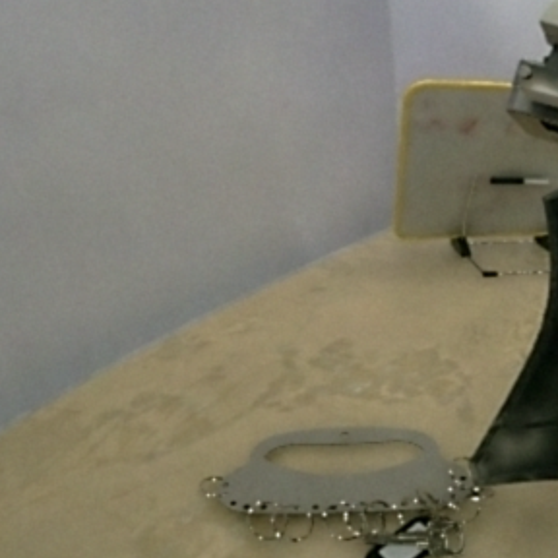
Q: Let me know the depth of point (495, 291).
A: ~489 mm.
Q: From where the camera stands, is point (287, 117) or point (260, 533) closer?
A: Point (260, 533).
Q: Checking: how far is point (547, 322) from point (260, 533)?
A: ~184 mm.
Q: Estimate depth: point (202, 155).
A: ~554 mm.
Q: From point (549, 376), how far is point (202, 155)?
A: ~498 mm.
